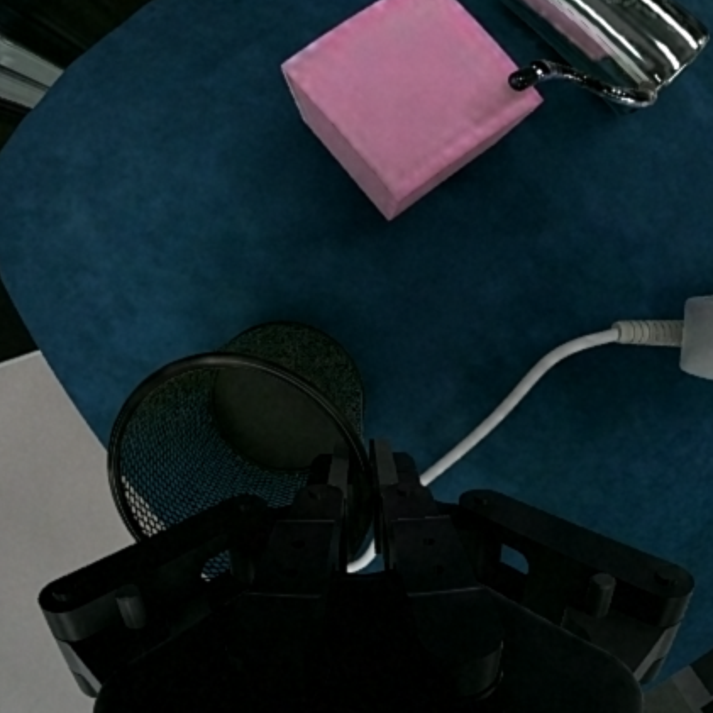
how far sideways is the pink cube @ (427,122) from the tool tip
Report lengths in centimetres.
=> 2.3 cm to the right
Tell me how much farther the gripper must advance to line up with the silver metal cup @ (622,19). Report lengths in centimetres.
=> 3.4 cm
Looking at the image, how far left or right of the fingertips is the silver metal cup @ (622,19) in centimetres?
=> 11.1 cm to the right
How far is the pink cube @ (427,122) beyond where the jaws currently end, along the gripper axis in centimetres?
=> 2.7 cm
